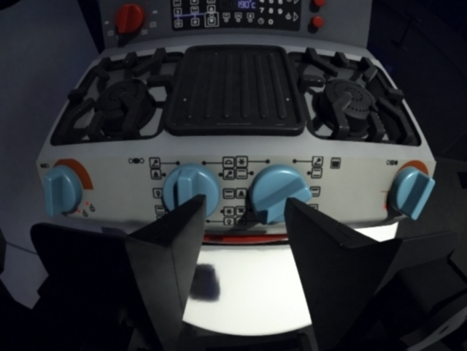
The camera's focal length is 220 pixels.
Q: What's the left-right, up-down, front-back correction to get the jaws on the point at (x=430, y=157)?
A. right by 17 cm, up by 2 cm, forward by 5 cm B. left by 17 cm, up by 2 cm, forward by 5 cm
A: A.
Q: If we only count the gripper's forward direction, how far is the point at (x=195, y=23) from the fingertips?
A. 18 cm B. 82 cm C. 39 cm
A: A.
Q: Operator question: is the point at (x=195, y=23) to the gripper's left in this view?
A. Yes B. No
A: A.
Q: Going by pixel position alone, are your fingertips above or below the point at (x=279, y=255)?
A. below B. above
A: B.
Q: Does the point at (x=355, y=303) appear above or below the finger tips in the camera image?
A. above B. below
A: B.
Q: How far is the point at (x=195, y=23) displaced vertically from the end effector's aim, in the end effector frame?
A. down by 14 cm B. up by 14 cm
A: B.
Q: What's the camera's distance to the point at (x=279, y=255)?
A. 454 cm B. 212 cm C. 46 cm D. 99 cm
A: C.
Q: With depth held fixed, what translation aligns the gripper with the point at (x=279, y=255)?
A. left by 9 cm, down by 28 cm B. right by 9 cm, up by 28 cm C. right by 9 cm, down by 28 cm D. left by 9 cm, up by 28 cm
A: C.
